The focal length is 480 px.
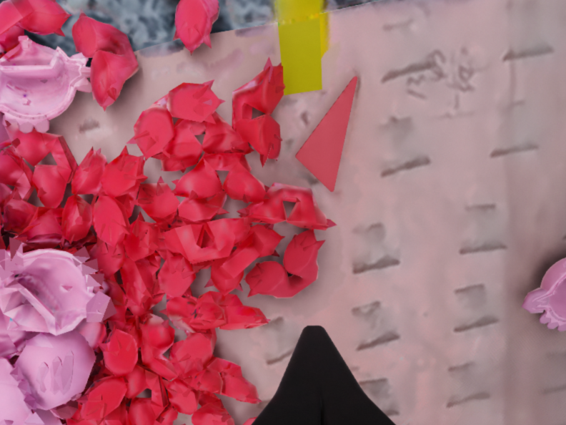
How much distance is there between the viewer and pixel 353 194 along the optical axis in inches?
7.15

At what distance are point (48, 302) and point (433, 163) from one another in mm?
144

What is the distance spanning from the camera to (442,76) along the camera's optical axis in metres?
0.172

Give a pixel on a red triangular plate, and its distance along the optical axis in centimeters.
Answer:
[327,154], 17.6 centimeters

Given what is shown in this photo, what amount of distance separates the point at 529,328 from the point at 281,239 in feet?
0.352

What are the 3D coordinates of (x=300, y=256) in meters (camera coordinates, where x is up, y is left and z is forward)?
(-0.016, -0.006, 0.178)

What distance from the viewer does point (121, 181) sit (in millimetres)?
167

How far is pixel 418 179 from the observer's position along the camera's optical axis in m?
0.180

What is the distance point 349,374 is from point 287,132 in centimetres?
10.7

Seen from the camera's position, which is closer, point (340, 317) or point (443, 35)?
point (443, 35)

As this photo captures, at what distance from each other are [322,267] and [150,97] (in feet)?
0.298

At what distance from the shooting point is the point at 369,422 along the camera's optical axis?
0.072m

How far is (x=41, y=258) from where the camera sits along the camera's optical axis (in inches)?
6.18

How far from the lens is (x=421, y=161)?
0.179 meters

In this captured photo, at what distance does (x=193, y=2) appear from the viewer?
6.24 inches

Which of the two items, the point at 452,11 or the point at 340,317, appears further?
the point at 340,317

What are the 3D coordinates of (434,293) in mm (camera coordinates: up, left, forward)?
(-32, -60, 191)
